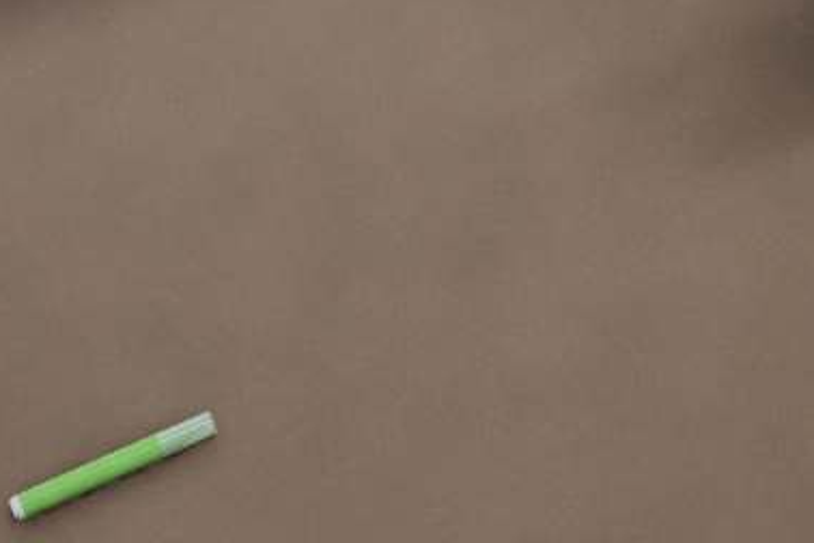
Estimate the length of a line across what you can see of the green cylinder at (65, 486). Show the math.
True size ≈ 9.5 cm
Edge pixels: (11, 510), (159, 445)
Size in pixels = √((159 - 11)² + (510 - 445)²) = 162 px
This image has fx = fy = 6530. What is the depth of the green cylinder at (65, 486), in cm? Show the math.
Distance from the camera = focal length · true size / size in pixels = 6530 · 9.5 / 162 = 382.9 cm
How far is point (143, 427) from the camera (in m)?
3.887
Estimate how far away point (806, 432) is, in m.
3.810
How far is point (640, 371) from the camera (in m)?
3.856
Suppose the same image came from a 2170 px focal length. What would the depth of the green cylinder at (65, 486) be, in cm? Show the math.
Distance from the camera = focal length · true size / size in pixels = 2170 · 9.5 / 162 = 127.3 cm
